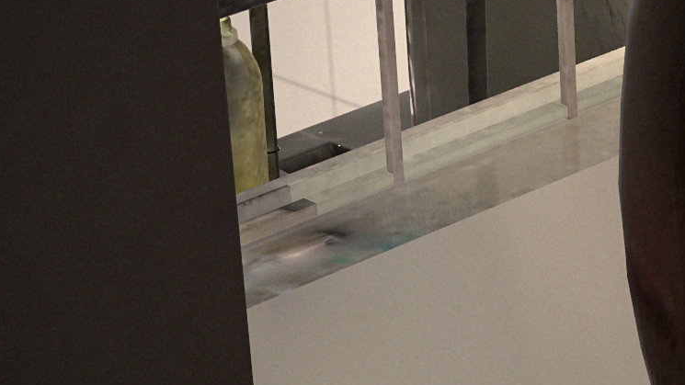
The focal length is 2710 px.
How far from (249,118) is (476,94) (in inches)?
9.02

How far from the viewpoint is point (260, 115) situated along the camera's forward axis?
2.21 meters

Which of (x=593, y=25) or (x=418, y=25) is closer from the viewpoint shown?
(x=593, y=25)

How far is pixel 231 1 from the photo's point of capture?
187.0cm

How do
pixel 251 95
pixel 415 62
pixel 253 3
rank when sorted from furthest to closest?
pixel 415 62, pixel 251 95, pixel 253 3

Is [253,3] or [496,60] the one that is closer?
[253,3]

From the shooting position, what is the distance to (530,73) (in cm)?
237.4

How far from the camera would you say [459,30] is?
243.4cm

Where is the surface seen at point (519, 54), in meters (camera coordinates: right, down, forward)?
(0.155, -0.121, 2.378)

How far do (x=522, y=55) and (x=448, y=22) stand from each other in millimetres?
98

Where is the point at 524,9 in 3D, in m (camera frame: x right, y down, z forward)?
(0.158, -0.159, 2.354)

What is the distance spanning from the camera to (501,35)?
2.39 meters

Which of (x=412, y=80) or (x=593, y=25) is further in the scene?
(x=412, y=80)

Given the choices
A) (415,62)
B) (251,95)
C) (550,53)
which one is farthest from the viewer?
(415,62)

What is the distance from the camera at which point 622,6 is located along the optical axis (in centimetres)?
225.4

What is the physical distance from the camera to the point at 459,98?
246.3cm

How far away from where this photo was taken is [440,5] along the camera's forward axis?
2444 millimetres

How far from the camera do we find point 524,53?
2.37 meters

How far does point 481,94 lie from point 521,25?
0.32 metres

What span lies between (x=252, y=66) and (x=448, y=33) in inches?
12.18

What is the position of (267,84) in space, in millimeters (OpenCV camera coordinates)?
(-63, -90, 2272)

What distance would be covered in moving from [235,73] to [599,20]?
32.2 centimetres

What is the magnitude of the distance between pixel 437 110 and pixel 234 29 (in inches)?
14.07
